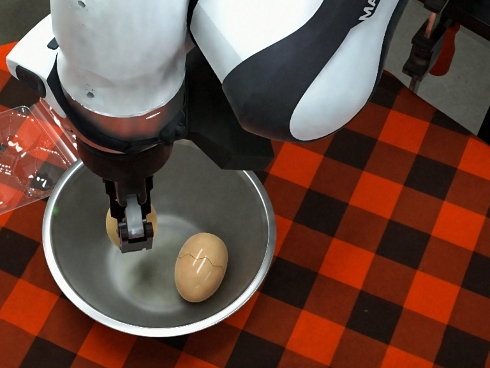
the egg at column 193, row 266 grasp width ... 43 mm
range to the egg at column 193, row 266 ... 918 mm
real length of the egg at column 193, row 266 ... 62 mm
